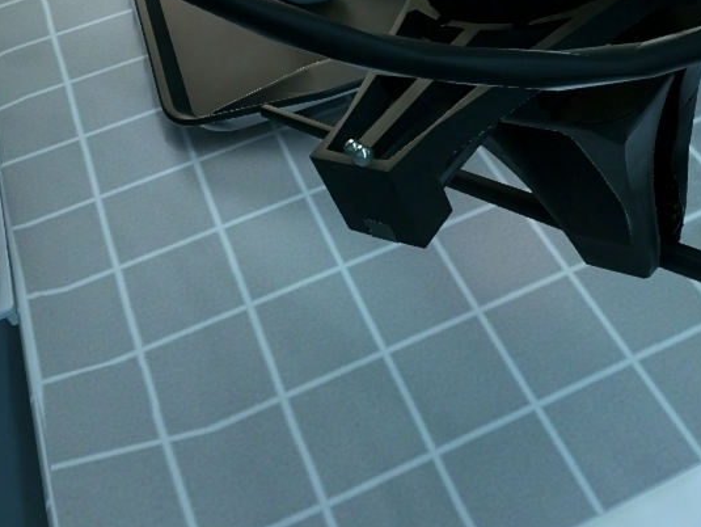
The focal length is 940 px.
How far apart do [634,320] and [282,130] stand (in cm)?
19.6

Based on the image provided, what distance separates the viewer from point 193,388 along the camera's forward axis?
365 mm

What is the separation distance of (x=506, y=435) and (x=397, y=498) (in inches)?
1.69

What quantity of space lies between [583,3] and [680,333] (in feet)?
0.639

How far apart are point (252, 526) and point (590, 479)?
0.114m

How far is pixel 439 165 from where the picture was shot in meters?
0.167

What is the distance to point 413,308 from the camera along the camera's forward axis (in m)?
0.368

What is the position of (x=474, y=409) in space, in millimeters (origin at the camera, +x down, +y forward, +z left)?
(52, 333, -45)

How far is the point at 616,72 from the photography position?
0.097m

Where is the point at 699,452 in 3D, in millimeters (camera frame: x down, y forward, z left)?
(64, 304, -116)

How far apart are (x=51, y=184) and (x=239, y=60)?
0.357 ft

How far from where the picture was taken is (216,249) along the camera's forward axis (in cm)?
41.0

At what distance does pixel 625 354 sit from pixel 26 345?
23.7cm

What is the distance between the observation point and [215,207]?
42.6cm

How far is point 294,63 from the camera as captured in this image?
18.78 inches

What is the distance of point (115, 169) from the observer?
0.456 m

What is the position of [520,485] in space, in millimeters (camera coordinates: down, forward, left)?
(74, 311, -57)

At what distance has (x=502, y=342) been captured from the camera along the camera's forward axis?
0.349m
